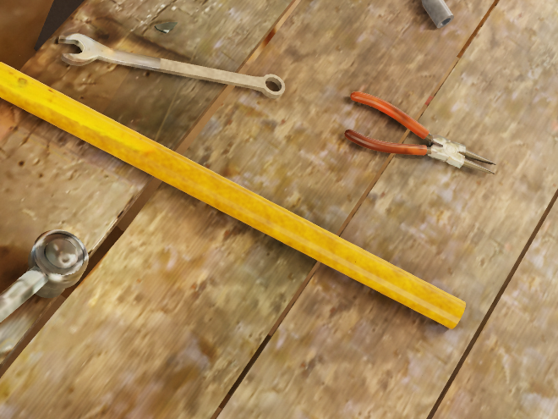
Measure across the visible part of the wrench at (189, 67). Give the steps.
True size ≈ 18.1 cm
Opposite edges: (81, 49), (283, 83)
Size in pixels = sqrt((283 - 81)^2 + (83 - 49)^2) = 205 px
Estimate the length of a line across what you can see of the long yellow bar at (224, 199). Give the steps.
True size ≈ 2.5 cm
Opposite edges: (219, 210), (234, 182)
Size in pixels = sqrt((234 - 219)^2 + (210 - 182)^2) = 32 px
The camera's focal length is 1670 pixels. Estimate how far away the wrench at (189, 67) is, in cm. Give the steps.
Distance from the camera = focal length * true size / size in pixels = 1670 * 18.1 / 205 = 147.4 cm
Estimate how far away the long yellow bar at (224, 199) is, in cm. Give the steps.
Distance from the camera = focal length * true size / size in pixels = 1670 * 2.5 / 32 = 130.5 cm
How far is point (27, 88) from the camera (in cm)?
132.0
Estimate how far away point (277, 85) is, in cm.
145.6
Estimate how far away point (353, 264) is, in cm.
136.9
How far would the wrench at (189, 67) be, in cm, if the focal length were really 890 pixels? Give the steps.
Distance from the camera = focal length * true size / size in pixels = 890 * 18.1 / 205 = 78.6 cm
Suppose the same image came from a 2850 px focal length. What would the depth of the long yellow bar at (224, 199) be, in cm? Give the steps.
Distance from the camera = focal length * true size / size in pixels = 2850 * 2.5 / 32 = 222.7 cm
